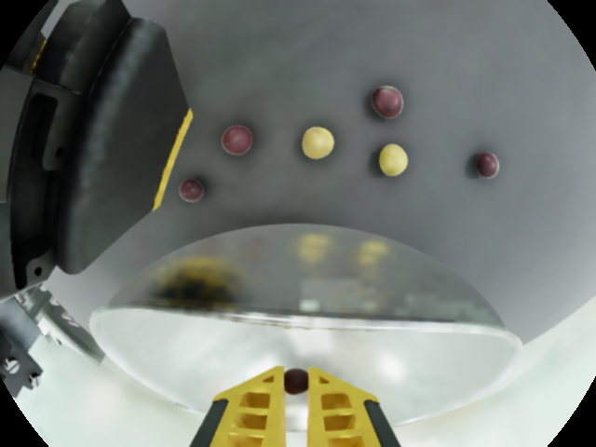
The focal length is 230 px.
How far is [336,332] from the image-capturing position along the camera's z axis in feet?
0.59

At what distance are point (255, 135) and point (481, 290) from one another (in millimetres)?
220

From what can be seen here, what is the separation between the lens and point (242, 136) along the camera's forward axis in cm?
9.8

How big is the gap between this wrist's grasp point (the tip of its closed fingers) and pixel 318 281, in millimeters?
85

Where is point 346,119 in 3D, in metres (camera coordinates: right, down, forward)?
(0.023, -0.049, 0.099)

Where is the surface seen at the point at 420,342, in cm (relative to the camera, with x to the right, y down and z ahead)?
(8.7, 8.4, 13.3)

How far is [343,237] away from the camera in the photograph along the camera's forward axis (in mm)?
58

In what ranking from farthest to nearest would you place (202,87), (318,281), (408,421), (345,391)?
(408,421) → (202,87) → (345,391) → (318,281)

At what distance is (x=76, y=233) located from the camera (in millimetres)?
34

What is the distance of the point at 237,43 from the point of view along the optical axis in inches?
3.21

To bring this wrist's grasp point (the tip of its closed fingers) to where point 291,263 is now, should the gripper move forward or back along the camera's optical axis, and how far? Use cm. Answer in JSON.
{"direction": "back", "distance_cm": 5.2}

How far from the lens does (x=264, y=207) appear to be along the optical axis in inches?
5.09

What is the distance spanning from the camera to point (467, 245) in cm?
13.2

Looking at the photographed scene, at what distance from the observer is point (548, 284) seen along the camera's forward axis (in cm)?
15.2

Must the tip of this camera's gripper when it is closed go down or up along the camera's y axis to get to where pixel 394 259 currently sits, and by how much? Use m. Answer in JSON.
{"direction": "up", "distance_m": 0.065}

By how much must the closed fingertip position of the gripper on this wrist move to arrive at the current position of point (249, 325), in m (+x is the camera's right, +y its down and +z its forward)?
(-0.040, 0.012, 0.080)

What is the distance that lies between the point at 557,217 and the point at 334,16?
9.01 inches

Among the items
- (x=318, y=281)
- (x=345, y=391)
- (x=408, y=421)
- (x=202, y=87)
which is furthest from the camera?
(x=408, y=421)

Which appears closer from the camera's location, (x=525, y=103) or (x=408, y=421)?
(x=525, y=103)

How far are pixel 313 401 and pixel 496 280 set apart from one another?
0.19 metres

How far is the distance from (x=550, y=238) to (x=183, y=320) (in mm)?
318

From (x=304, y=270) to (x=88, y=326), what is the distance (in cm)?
61.6

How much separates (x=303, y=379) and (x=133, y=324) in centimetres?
9.4

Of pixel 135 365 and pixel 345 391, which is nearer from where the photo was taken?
pixel 345 391

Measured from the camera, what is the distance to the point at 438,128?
9.5cm

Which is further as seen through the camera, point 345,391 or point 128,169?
point 345,391

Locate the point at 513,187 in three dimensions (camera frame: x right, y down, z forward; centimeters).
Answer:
(14.3, -2.4, 10.4)
